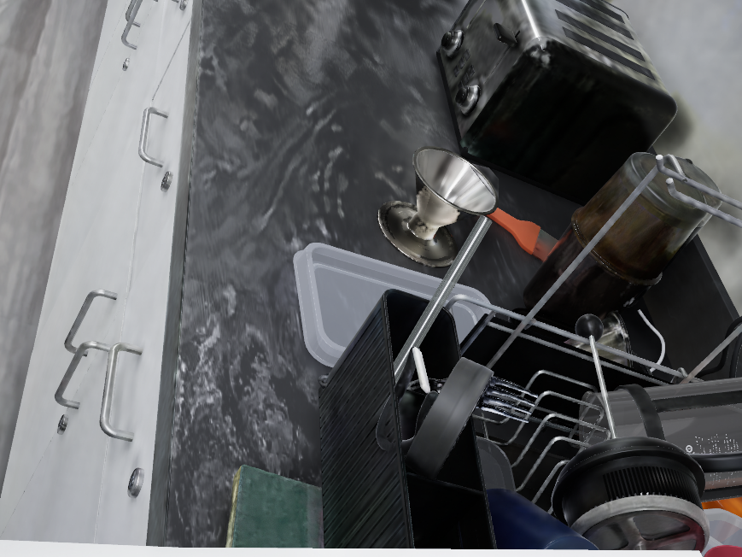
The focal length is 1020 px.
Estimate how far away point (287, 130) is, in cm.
114.1
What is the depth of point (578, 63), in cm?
124.5
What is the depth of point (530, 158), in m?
1.33
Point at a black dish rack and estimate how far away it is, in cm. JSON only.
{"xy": [564, 371], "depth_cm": 84.4}
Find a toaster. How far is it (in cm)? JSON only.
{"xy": [582, 80], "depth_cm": 125.9}
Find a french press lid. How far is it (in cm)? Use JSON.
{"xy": [651, 513], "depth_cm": 64.5}
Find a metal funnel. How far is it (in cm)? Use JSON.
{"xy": [412, 231], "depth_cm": 110.8}
